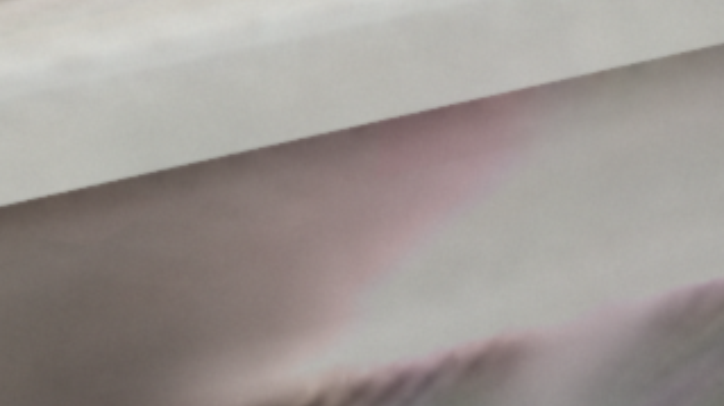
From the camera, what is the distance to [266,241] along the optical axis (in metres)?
0.338

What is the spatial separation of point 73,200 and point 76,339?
0.024m

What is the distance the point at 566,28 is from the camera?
0.322 meters

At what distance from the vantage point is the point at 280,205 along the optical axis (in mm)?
335

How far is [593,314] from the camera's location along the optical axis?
0.381 metres

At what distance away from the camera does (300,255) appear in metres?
0.343

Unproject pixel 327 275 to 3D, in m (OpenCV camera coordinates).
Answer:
(-0.005, 0.011, 0.348)

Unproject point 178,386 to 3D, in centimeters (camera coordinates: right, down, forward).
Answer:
(-2.7, 2.7, 34.6)

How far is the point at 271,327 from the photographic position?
13.72 inches

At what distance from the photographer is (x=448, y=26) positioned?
31.3 centimetres

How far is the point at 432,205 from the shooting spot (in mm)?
349

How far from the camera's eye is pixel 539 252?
36.6cm

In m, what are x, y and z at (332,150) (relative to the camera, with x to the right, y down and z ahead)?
(-0.004, -0.007, 0.334)
